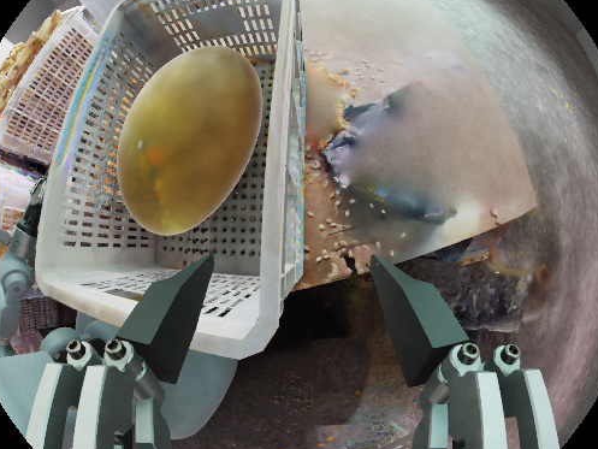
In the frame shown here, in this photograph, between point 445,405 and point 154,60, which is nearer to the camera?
point 445,405

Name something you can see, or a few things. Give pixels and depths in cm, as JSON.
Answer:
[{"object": "pumpkin", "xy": [205, 135], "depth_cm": 26.9}, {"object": "plastic basket", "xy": [271, 263], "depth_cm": 15.2}]

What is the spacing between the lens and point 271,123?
16.0 cm

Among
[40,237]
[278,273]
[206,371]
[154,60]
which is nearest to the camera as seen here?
[278,273]

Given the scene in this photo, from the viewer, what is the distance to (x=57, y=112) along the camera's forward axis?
46.1cm

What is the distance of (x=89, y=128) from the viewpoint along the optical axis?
261 millimetres

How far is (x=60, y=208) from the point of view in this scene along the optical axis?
8.77 inches

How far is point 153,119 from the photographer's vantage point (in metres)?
0.24

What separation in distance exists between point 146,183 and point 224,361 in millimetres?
492

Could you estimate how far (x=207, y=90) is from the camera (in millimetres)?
264

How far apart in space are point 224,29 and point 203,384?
0.81 m

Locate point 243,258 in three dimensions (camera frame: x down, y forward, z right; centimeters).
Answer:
(6.3, 43.7, -10.3)

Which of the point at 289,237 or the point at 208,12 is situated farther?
the point at 208,12

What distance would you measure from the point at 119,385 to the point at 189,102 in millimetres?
305

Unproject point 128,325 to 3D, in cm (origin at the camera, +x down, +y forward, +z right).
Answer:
(2.8, 5.1, -4.7)

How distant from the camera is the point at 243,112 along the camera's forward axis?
12.15 inches

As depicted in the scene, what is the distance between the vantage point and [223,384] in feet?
1.67

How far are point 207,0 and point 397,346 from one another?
538 mm
